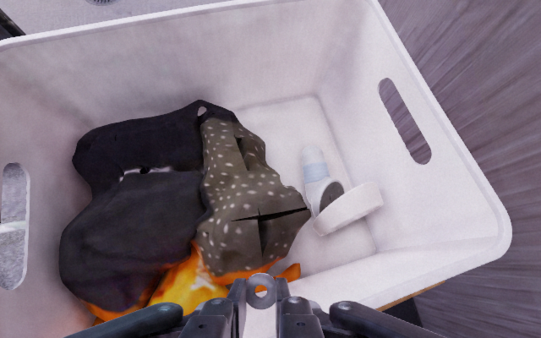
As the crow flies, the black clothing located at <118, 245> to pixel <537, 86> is 539mm.
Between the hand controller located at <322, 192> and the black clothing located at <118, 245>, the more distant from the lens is the hand controller.
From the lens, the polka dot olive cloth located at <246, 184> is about 259mm away.
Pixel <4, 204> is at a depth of 969mm.
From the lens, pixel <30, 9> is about 1288mm away.
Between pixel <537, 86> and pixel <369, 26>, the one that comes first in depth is pixel <369, 26>.
